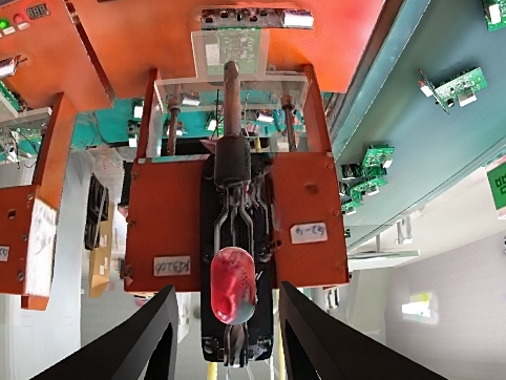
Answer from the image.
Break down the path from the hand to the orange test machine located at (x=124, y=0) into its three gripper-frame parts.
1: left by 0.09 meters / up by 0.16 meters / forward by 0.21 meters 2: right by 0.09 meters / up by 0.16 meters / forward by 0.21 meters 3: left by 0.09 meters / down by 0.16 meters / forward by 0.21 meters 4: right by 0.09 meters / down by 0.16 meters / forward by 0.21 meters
1

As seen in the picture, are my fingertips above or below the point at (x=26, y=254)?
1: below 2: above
1

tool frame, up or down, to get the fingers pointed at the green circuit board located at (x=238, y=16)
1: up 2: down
1

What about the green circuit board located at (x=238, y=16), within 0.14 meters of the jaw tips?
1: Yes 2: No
2

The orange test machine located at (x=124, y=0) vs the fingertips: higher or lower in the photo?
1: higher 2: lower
1

